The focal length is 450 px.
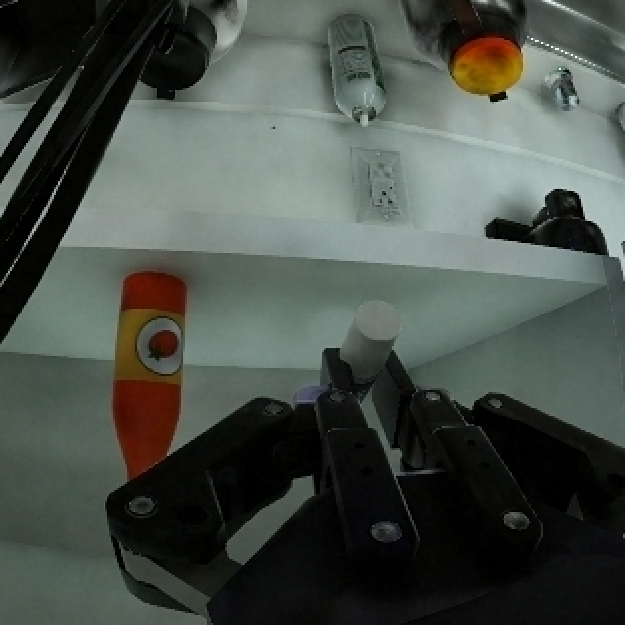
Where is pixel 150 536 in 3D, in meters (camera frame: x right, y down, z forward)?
(-0.029, 0.042, 0.073)

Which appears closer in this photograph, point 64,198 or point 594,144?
point 64,198

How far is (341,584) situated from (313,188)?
52.8 cm

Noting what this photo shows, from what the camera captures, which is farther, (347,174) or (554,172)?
(554,172)

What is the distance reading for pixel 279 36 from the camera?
0.60m

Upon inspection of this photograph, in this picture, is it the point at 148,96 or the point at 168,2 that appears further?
the point at 148,96

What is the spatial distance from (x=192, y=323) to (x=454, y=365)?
23.8 cm

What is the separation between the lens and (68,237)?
0.547 feet

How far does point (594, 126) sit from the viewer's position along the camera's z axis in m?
0.71

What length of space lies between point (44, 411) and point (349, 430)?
0.43m

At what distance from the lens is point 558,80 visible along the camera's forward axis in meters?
0.63

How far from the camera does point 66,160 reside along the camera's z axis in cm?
6.5

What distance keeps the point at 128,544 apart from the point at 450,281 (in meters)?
0.19

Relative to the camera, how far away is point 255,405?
4.68 inches

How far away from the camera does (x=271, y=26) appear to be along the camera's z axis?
0.58 metres

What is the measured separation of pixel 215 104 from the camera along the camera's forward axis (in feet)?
1.79

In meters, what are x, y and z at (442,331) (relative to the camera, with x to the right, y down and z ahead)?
(0.095, 0.014, 0.321)
